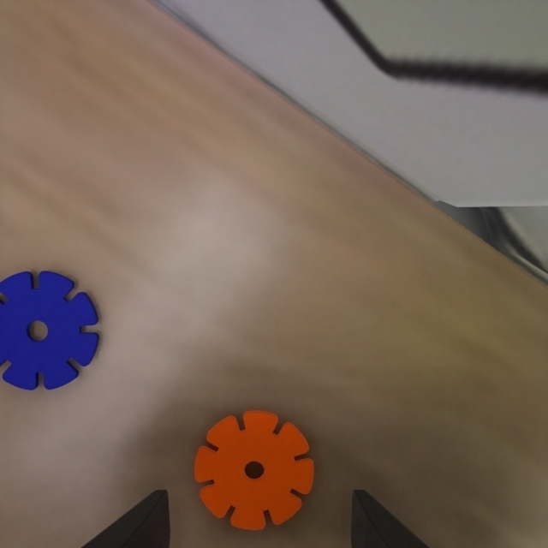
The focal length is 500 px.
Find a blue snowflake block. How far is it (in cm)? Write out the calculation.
Location: (15, 325)
Opposite edges: (49, 271), (49, 389)
Size in pixels = 389 − 271 = 118 px
Actual size ≈ 3.2 cm
Distance from the camera = focal length × actual size / size in pixels = 500 × 3.2 / 118 = 13.6 cm
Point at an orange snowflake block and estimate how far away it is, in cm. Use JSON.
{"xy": [277, 487], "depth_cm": 13.8}
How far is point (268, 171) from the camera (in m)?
0.137
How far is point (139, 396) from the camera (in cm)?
13.9
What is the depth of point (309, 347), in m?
0.139
